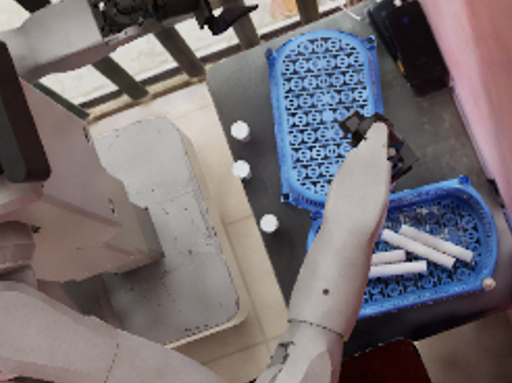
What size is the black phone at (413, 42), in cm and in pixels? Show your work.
True span ≈ 18.0 cm
Edges: (398, 4), (435, 93)
Span in the image = √((435 − 398)² + (93 − 4)²) = 96 px
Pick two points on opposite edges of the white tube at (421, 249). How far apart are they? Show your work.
True span ≈ 13.8 cm
Edges: (383, 233), (453, 263)
Span in the image = √((453 − 383)² + (263 − 233)²) = 76 px
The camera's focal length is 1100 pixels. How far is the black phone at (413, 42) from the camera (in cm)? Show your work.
Distance from the camera = focal length × true span / span in the image = 1100 × 18.0 / 96 = 206.2 cm
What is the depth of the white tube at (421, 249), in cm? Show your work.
Distance from the camera = focal length × true span / span in the image = 1100 × 13.8 / 76 = 199.7 cm
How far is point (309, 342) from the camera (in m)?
1.606
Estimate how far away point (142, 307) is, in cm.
249.4
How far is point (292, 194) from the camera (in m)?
2.058
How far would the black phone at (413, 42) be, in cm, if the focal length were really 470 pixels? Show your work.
Distance from the camera = focal length × true span / span in the image = 470 × 18.0 / 96 = 88.1 cm
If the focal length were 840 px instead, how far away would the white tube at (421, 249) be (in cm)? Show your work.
Distance from the camera = focal length × true span / span in the image = 840 × 13.8 / 76 = 152.5 cm
